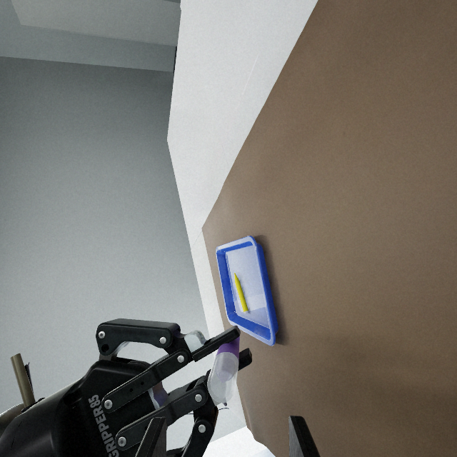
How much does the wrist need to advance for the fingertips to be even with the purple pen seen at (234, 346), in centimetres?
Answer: About 6.3 centimetres.
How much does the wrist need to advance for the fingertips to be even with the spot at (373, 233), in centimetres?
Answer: About 20.8 centimetres.
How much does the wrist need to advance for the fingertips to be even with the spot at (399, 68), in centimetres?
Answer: About 13.9 centimetres.
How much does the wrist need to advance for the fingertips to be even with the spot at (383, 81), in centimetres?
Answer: About 15.8 centimetres.
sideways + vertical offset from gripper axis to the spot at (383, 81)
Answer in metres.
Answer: Right: 0.180 metres, up: 0.275 metres.
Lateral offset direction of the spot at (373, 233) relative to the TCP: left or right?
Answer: Right.
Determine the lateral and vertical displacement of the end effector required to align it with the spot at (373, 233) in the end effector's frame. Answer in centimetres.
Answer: Right: 19.1 centimetres, up: 10.1 centimetres.
